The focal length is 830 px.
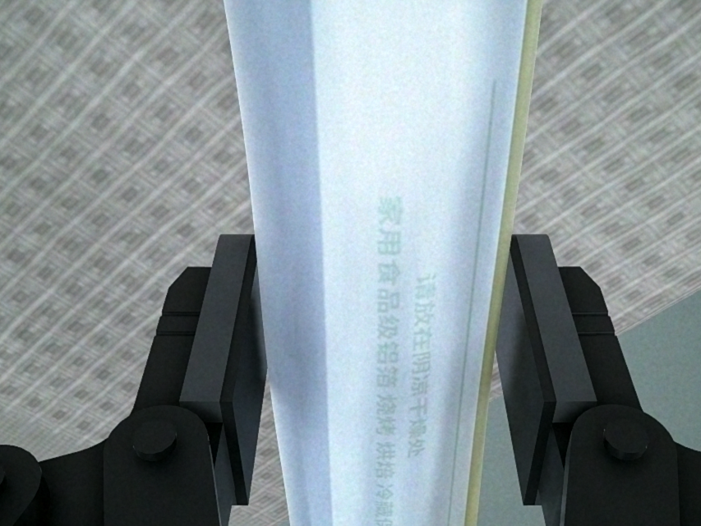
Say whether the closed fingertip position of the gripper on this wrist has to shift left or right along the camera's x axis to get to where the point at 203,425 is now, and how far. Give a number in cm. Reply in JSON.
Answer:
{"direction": "left", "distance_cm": 2.3}

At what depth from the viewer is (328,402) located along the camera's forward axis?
0.118m

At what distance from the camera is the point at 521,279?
0.397 feet

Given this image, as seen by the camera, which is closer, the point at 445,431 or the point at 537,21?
the point at 537,21

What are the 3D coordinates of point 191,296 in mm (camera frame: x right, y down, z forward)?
(-24, 5, 125)

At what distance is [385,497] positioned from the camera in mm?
129

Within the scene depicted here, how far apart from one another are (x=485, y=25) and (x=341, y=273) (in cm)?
3.4

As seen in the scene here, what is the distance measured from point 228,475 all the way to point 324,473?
0.023m

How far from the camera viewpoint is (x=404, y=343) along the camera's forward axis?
10.8 centimetres

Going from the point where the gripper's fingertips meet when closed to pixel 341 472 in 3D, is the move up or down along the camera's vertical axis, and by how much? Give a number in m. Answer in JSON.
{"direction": "down", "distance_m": 0.026}

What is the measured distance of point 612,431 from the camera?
0.316 ft

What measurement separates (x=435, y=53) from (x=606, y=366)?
54 mm

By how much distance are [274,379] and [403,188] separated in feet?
0.158

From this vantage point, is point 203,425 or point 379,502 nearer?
point 203,425

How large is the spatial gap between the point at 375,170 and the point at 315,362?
34 millimetres

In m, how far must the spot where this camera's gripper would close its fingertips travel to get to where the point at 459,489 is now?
0.034

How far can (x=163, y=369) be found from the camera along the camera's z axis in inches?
4.48

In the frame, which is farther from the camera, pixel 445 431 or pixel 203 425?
pixel 445 431

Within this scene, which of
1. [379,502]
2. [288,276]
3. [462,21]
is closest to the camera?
[462,21]

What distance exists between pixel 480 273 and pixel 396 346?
14 mm

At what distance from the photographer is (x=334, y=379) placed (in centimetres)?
11.4

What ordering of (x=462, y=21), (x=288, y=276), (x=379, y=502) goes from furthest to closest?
(x=379, y=502) → (x=288, y=276) → (x=462, y=21)

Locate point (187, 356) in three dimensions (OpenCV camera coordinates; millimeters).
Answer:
(-22, 13, 116)

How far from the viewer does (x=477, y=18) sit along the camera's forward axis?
3.21 inches

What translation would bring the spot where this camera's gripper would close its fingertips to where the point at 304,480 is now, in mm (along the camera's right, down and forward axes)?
(-13, 30, 1)

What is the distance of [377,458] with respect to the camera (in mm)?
123

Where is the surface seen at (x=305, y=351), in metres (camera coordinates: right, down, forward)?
(-0.006, 0.012, 0.114)
